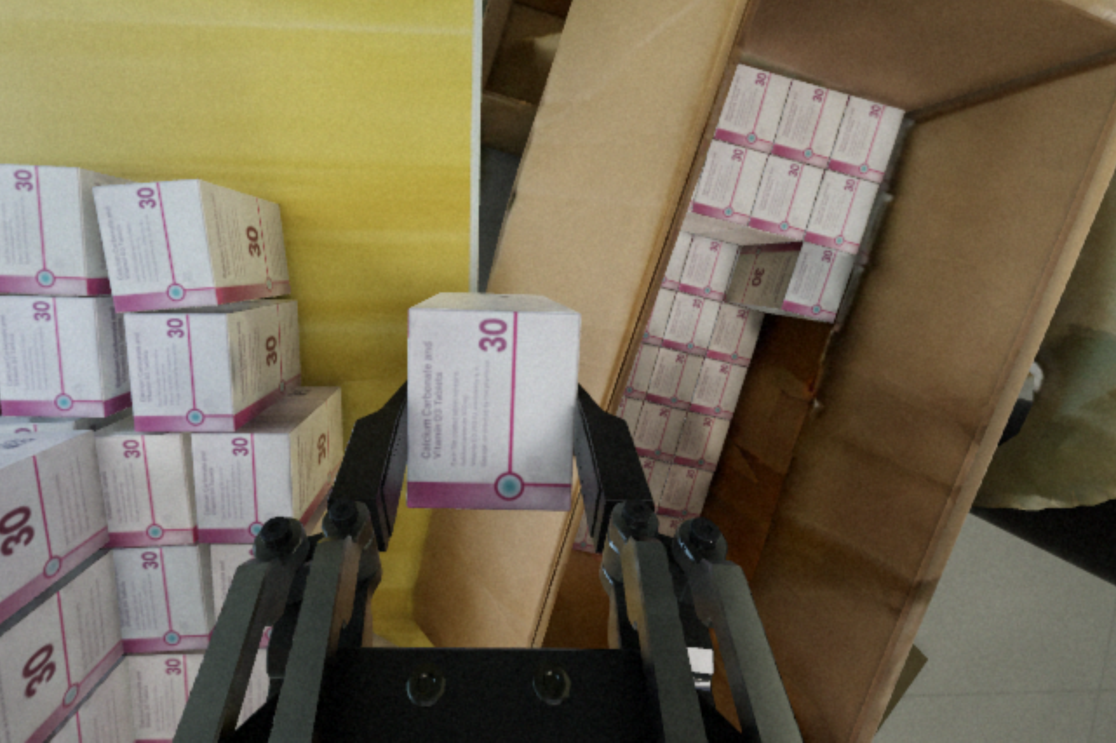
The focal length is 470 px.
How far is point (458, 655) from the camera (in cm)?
7.7
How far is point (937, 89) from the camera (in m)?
0.357
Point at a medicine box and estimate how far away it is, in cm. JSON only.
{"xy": [514, 359], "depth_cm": 13.8}
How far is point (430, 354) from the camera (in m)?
0.137
